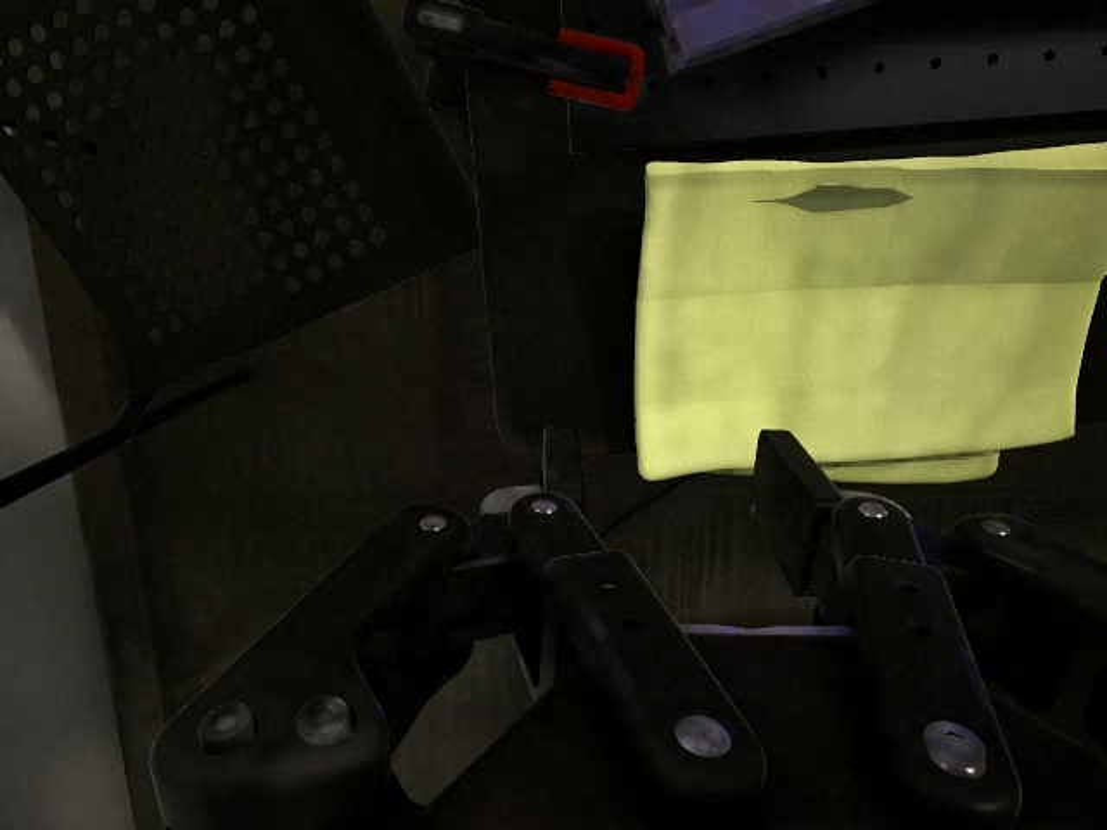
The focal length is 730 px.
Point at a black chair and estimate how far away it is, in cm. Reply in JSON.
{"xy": [422, 165], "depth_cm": 63.5}
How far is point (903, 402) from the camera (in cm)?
35.3
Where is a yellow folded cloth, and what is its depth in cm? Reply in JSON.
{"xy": [888, 284], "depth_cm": 33.0}
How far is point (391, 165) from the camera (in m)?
0.622
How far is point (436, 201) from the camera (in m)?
0.637
